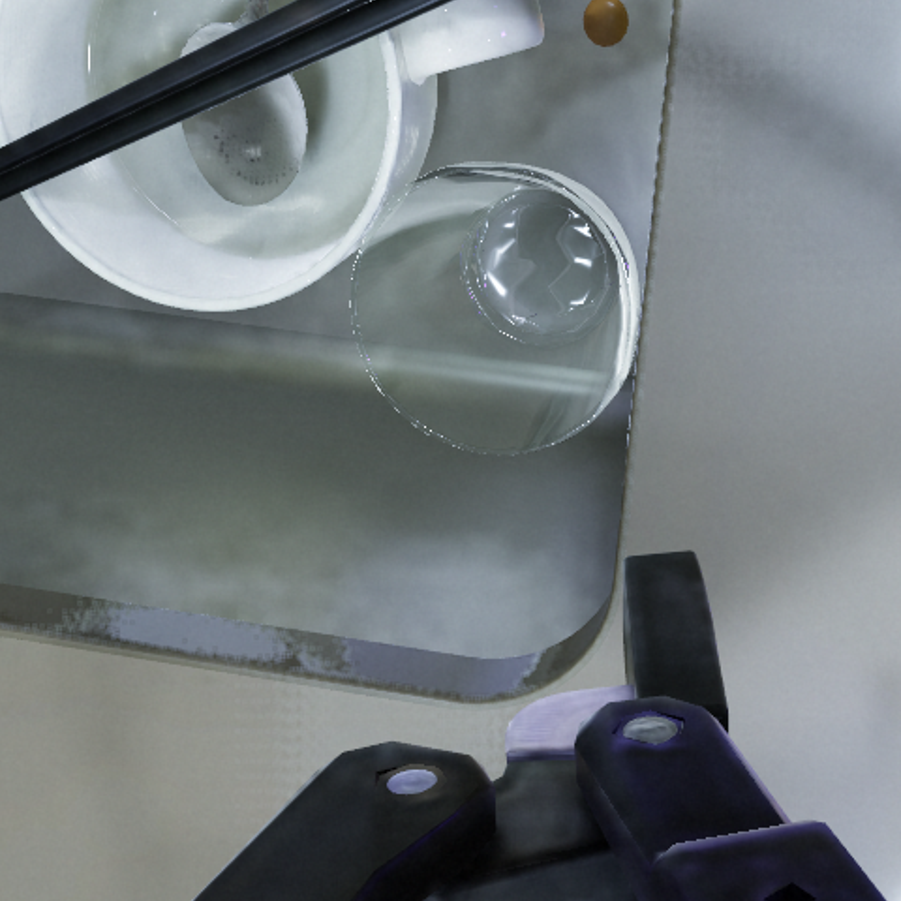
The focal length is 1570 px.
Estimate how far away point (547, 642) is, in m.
0.364
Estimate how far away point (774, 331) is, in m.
0.282
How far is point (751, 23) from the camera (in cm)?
26.2
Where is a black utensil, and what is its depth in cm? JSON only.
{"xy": [274, 61], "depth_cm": 37.7}
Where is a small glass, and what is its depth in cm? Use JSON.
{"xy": [457, 303], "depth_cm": 45.5}
